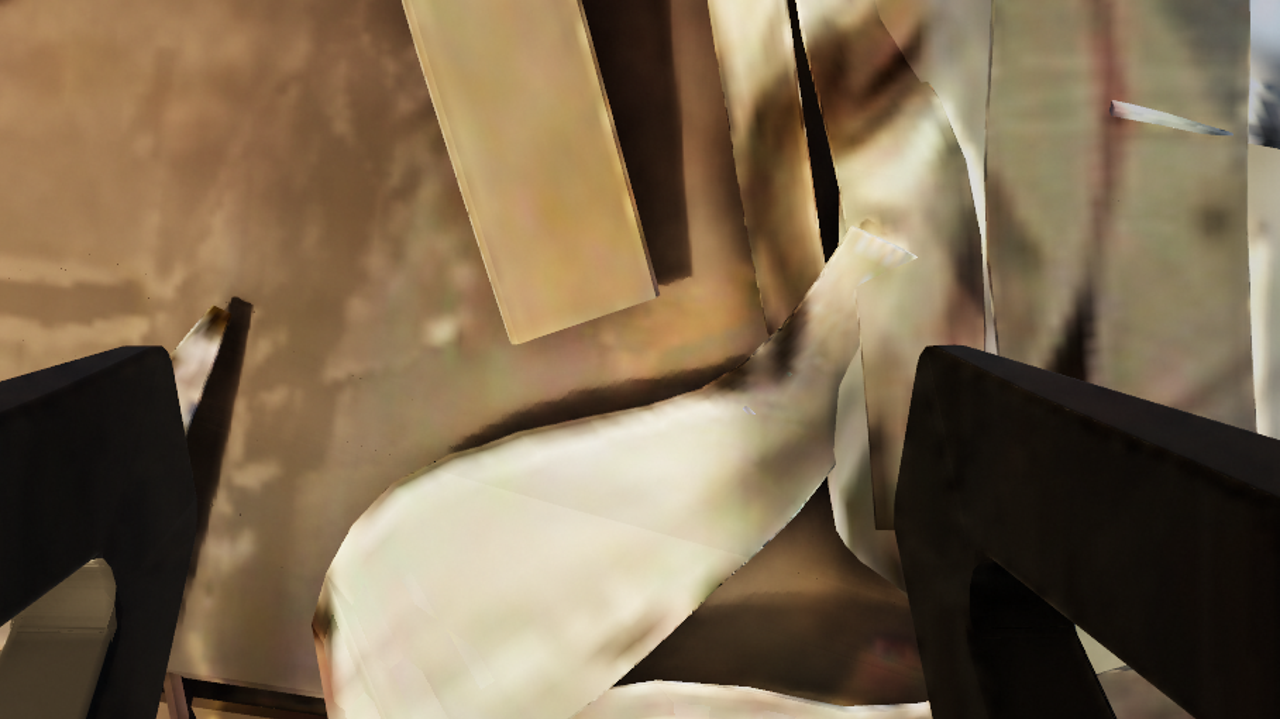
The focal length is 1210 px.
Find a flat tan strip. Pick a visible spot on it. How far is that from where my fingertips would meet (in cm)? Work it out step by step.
Where the fingertips would meet: at (545, 431), depth ≈ 8.1 cm
Flat tan strip: at (574, 238), depth ≈ 14.8 cm
Ahead = object depth - fingertip depth = 14.8 - 8.1 = 6.7 cm
Right of the fingertips ≈ 0.3 cm
Down from the fingertips ≈ -1.8 cm
Total distance = sqrt(ahead^2 + right^2 + down^2) = sqrt(6.7^2 + 0.3^2 + (-1.8)^2) = 6.9 cm
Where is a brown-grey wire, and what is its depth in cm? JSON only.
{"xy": [182, 707], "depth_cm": 16.1}
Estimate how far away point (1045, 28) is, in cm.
12.1
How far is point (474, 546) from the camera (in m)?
0.143
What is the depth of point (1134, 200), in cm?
12.5
